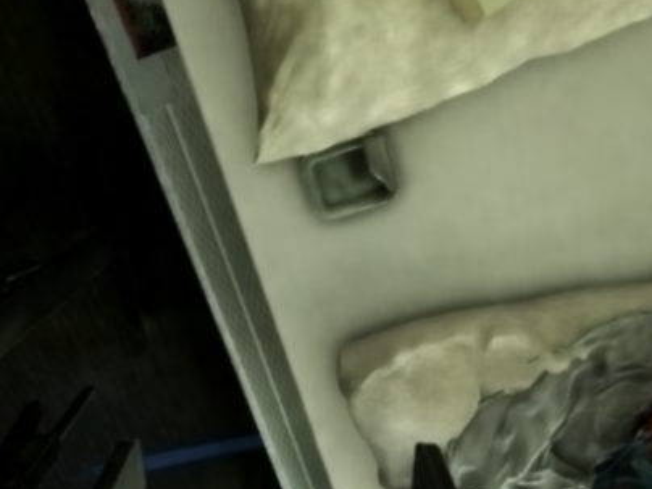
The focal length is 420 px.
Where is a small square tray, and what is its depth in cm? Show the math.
Location: (338, 175)
Endpoints: (308, 190), (393, 161)
Apparent size = √((393 - 308)² + (190 - 161)²) = 90 px
Real size ≈ 5.2 cm
Depth = focal length · real size / apparent size = 420 · 5.2 / 90 = 24.3 cm
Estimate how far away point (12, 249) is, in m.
1.071
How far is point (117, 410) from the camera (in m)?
1.230
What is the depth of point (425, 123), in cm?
24.3
